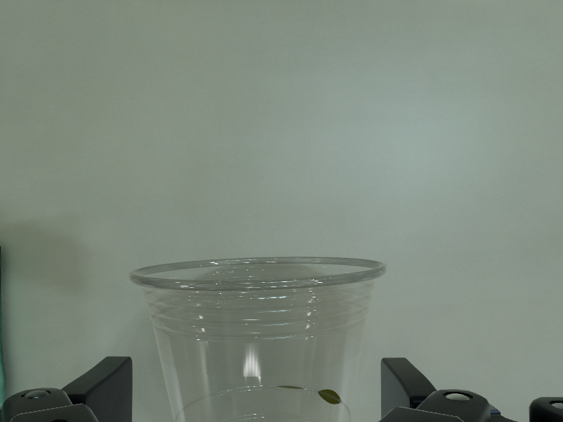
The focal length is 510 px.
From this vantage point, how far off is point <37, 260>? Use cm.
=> 24.5
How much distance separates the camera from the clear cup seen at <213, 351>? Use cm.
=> 15.6
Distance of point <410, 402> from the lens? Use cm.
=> 11.1
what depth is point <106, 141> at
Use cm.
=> 26.1
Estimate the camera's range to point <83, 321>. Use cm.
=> 23.7
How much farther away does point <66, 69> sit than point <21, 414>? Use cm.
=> 19.2
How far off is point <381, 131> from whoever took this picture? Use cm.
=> 25.9
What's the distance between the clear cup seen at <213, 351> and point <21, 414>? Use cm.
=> 7.9
